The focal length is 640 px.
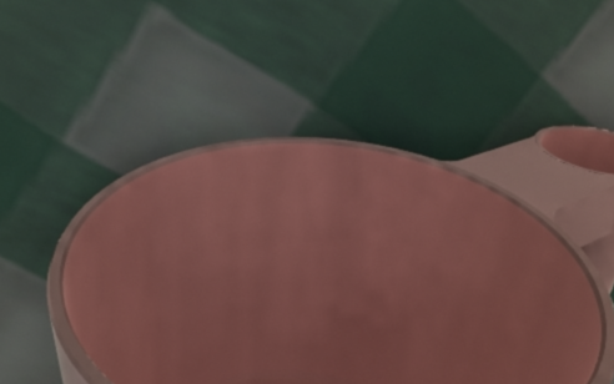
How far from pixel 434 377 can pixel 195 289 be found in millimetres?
52

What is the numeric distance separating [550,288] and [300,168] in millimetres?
49

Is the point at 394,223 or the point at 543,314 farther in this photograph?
the point at 394,223

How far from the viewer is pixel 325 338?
14.5cm

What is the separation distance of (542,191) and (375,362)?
0.179 ft

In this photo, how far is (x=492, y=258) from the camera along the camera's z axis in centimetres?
11.5

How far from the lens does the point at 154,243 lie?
0.115 meters

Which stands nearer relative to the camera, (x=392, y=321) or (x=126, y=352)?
(x=126, y=352)

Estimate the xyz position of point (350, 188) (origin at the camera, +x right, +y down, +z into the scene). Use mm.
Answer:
(8, -1, 127)

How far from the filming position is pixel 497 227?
112mm

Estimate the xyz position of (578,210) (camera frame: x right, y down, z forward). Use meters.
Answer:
(0.045, 0.003, 0.112)

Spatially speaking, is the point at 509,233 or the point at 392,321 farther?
the point at 392,321

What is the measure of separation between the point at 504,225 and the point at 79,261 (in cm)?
6.9

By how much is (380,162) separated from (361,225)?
0.047 feet

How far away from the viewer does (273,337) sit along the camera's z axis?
14.5 cm

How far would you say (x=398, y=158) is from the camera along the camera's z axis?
121mm

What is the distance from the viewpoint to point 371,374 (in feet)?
0.476

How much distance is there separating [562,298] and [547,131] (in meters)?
0.048

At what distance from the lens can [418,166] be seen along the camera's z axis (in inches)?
4.72

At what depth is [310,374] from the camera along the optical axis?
150 mm

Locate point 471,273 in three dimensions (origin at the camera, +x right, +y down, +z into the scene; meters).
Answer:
(0.030, 0.015, 0.119)
